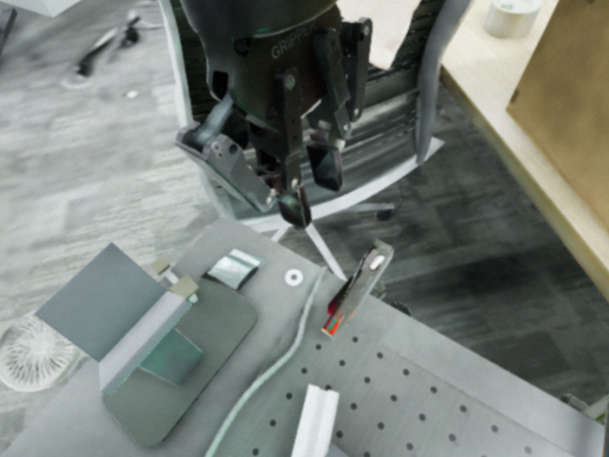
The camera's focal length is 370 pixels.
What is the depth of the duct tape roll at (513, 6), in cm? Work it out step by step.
Real span ≈ 8.6 cm
Opposite edges: (489, 6), (535, 21)
Apparent span = √((535 - 489)² + (21 - 6)²) = 48 px
Depth = focal length × real span / apparent span = 370 × 8.6 / 48 = 66.3 cm
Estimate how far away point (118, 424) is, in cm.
33.7
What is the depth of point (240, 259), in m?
0.414
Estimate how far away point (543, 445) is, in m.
0.287
